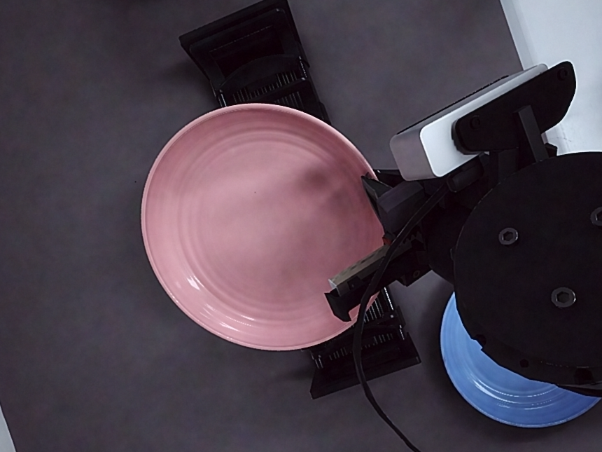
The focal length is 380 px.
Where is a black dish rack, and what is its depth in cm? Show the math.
Pixel: (281, 52)
Endpoints: (213, 91), (306, 58)
Span in pixels = sqrt((306 - 213)**2 + (91 - 58)**2) = 99 px
Physical span ~ 11.5 cm
Depth = focal length * physical span / span in pixels = 380 * 11.5 / 99 = 44.1 cm
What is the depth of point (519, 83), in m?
0.153
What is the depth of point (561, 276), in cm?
9.8
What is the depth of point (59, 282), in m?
0.491
